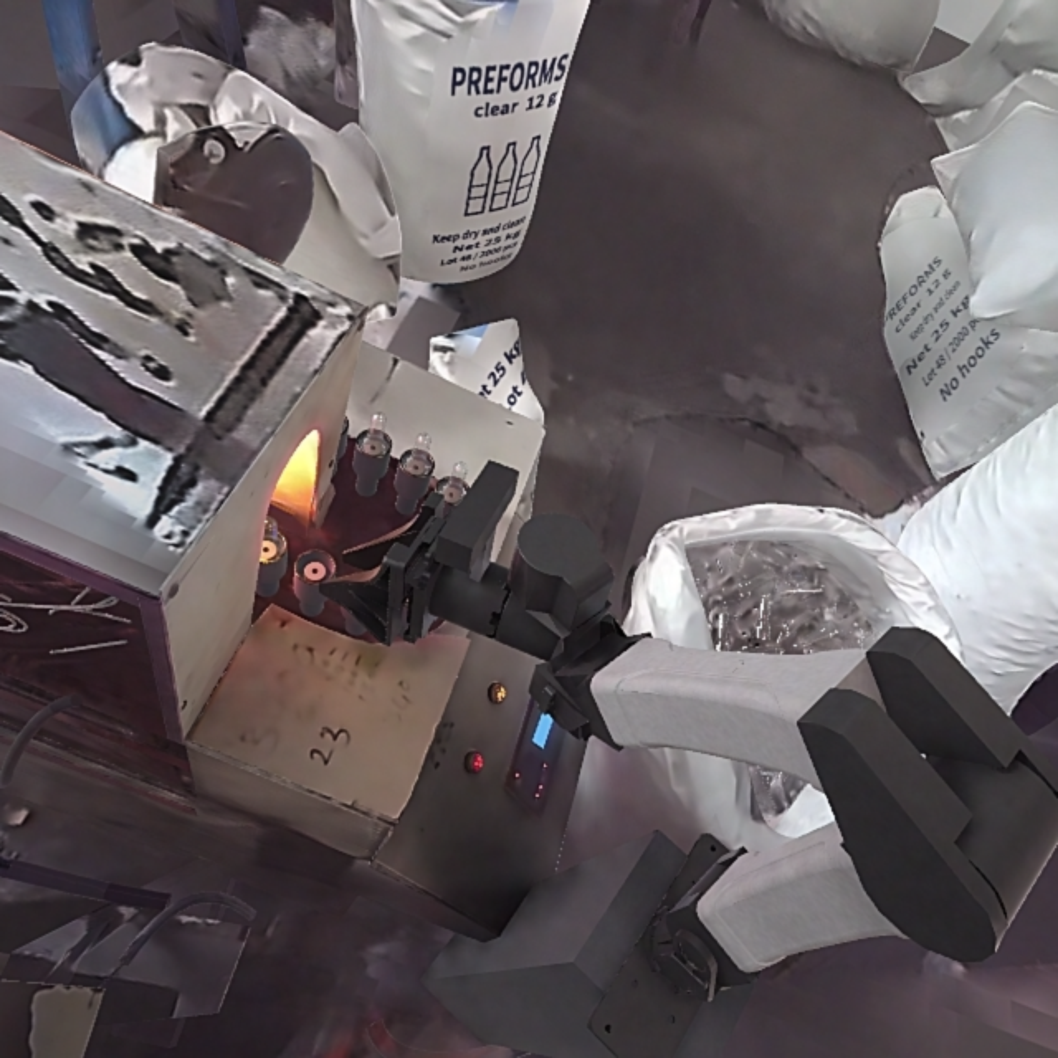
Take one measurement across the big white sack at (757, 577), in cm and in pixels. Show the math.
Real size ≈ 40.6 cm
Edges: (630, 569), (935, 589)
Size in pixels = √((935 - 630)² + (589 - 569)²) = 306 px
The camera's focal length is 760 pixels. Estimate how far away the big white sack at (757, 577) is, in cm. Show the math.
Depth = focal length · real size / size in pixels = 760 · 40.6 / 306 = 100.8 cm
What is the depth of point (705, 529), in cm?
97.7
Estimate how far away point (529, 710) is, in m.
1.10
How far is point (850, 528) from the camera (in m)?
1.03
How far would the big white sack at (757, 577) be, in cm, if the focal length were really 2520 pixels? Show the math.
Depth = focal length · real size / size in pixels = 2520 · 40.6 / 306 = 334.4 cm
